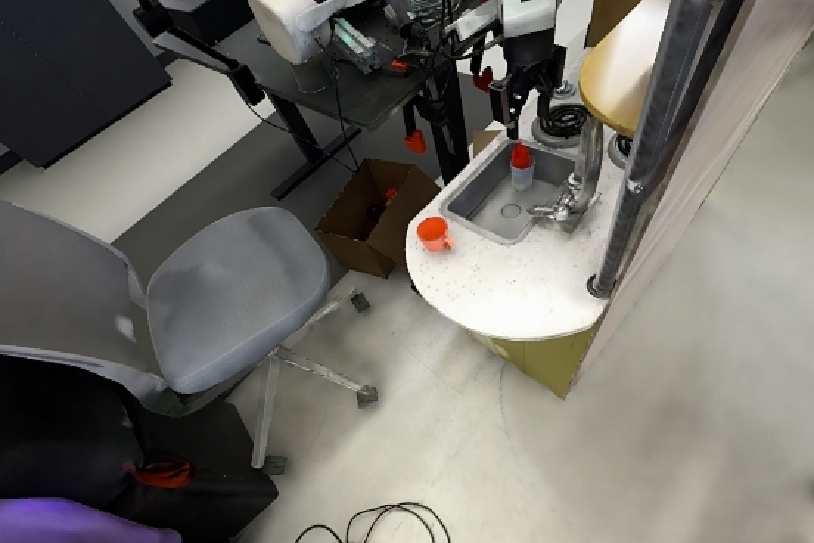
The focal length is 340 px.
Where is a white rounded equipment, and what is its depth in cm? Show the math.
Location: (300, 34)
Endpoints: (247, 0), (333, 34)
Size in the image = √((333 − 247)² + (34 − 0)²) = 92 px
Real size ≈ 17.6 cm
Distance = focal length × real size ÷ size in the image = 340 × 17.6 ÷ 92 = 65.0 cm
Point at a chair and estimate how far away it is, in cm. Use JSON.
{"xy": [247, 270], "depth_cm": 84.3}
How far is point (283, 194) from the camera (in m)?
1.719
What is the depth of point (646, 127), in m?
0.302
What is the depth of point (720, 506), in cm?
79.4
